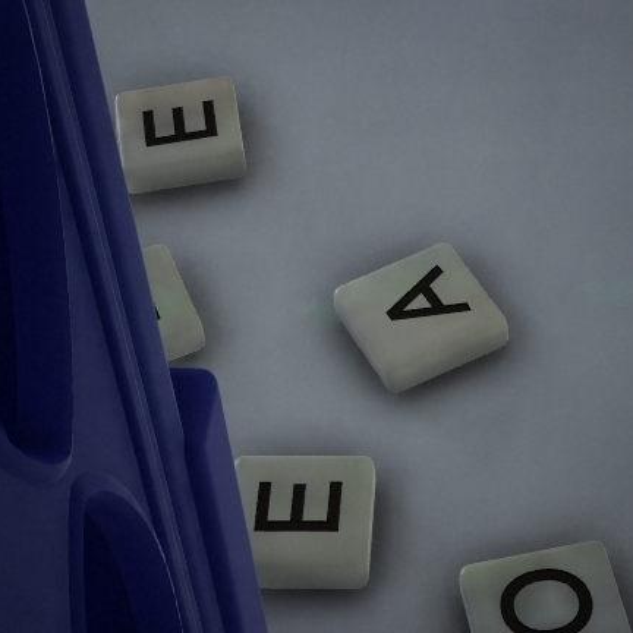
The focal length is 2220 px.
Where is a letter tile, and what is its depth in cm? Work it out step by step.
Position in the image: (409, 296)
Edge pixels: (357, 344), (483, 288)
Size in pixels = √((483 - 357)² + (344 - 288)²) = 138 px
Real size ≈ 1.9 cm
Distance from the camera = focal length × real size / size in pixels = 2220 × 1.9 / 138 = 30.6 cm
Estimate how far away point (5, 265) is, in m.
0.164
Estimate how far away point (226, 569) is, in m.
0.201
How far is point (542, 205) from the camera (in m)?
0.327
